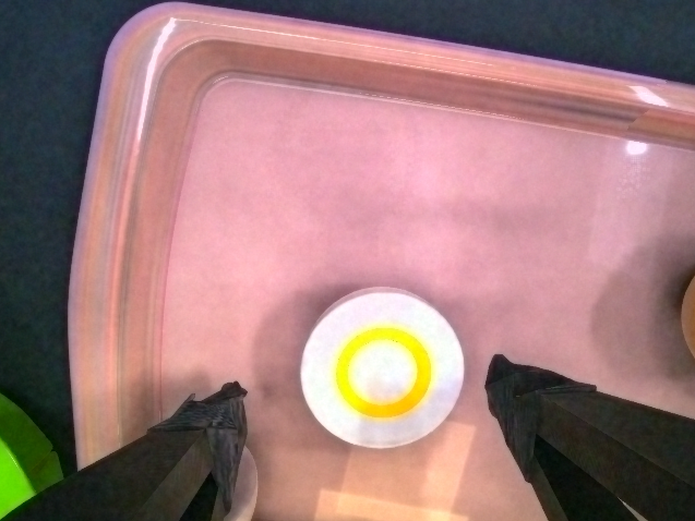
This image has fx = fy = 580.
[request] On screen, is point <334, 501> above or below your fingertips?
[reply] In the picture, point <334, 501> is below the fingertips.
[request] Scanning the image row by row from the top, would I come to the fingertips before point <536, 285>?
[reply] No.
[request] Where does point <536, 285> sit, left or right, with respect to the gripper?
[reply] Horizontally, point <536, 285> is offset from the gripper to the right.
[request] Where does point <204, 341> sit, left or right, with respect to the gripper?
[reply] Horizontally, point <204, 341> is offset from the gripper to the left.
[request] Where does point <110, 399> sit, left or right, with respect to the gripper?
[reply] Horizontally, point <110, 399> is offset from the gripper to the left.
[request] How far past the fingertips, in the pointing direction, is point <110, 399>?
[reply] In the pointing direction, the distance still to close between the jaws and point <110, 399> is 0.7 centimetres.
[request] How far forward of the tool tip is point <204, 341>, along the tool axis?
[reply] Measured along the approach axis, the fingertips are short of point <204, 341> by 1.9 centimetres.
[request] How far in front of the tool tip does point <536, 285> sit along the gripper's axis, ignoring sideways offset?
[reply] The fingertips would draw level with point <536, 285> after a forward move of 2.1 centimetres.
